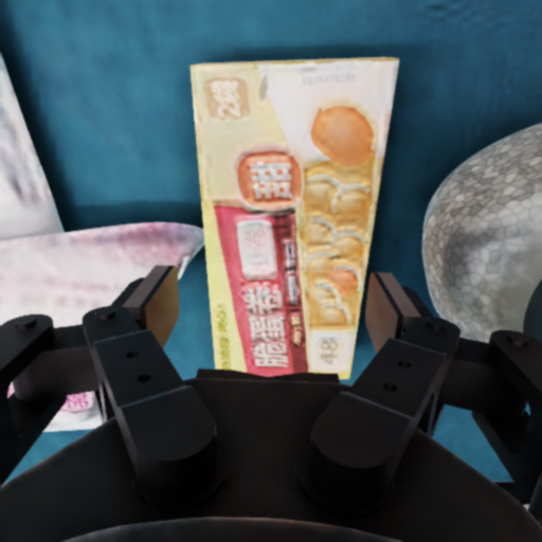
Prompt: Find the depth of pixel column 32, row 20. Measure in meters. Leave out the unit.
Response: 0.16

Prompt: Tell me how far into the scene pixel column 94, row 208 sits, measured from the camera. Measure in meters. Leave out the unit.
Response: 0.20

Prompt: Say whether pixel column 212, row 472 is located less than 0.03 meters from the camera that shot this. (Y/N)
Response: N

